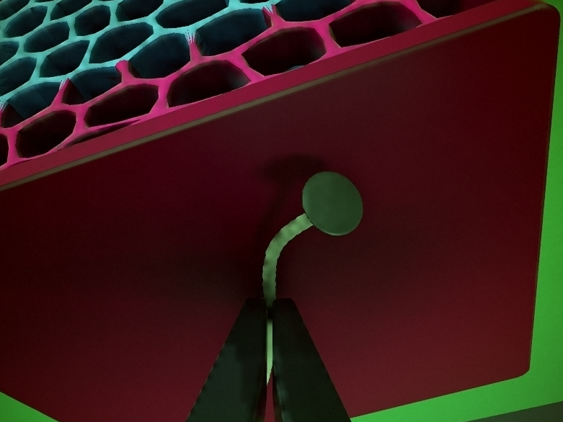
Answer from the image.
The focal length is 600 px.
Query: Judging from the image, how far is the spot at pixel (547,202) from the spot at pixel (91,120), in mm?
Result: 339
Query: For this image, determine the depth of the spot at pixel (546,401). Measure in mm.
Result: 683
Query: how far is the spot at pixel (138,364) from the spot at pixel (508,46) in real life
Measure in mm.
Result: 105
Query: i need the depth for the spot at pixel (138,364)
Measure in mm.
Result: 141
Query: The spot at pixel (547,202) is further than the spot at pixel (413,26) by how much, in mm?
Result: 285
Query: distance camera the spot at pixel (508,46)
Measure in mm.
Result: 82
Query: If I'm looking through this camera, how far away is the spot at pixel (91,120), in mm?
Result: 99
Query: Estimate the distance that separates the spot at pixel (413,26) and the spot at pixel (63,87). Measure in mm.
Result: 61
